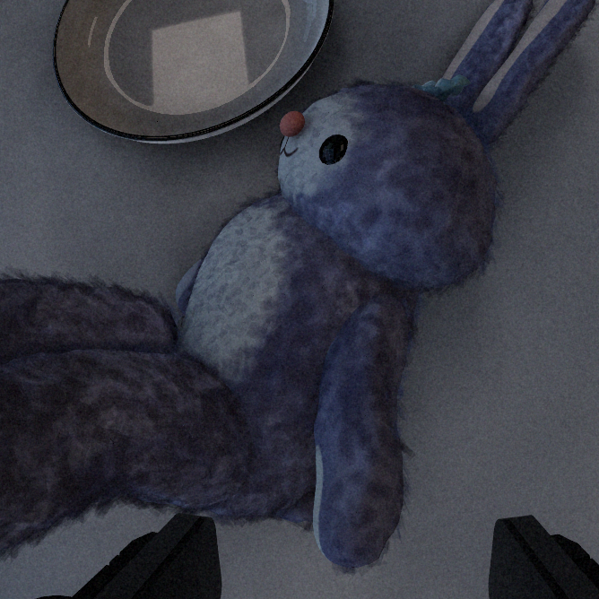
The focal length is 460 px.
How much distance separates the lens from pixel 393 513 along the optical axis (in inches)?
4.90

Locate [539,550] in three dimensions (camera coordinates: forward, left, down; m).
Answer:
(0.061, -0.038, 0.043)

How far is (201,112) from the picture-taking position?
258 mm

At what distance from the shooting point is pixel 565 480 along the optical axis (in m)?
0.256

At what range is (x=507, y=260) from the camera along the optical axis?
259 millimetres

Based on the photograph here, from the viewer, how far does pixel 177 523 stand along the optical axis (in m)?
0.079

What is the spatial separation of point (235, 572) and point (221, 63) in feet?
1.057

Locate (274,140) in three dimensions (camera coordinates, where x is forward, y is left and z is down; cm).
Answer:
(26.4, 1.6, -9.5)

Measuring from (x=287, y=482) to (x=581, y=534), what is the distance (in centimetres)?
23.9

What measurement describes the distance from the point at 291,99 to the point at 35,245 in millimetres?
190

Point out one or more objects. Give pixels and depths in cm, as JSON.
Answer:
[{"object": "purple rabbit doll", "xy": [127, 382], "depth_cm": 13.9}, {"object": "white plate", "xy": [169, 64], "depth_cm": 26.0}]

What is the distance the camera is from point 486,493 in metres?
0.258

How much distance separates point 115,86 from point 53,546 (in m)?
0.314

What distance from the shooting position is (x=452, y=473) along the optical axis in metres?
0.258

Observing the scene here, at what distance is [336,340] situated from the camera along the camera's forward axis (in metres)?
0.166
